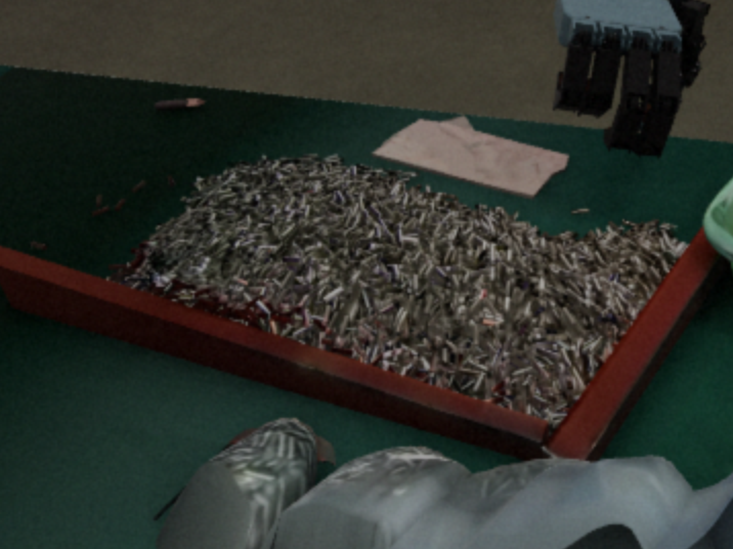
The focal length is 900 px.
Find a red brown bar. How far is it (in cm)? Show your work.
Pixel: (682, 304)
Edge pixels: (620, 340), (658, 367)
Apparent size = sqrt((658 - 620)^2 + (367 - 340)^2) = 47 px
Real size ≈ 3.8 cm
Depth = focal length * real size / apparent size = 900 * 3.8 / 47 = 72.8 cm
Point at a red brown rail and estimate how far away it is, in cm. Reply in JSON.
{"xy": [328, 369], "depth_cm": 69.0}
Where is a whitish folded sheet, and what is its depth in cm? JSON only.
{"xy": [494, 171], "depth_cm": 94.5}
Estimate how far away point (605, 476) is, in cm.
47.3
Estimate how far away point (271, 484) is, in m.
0.602
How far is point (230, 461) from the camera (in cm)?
62.2
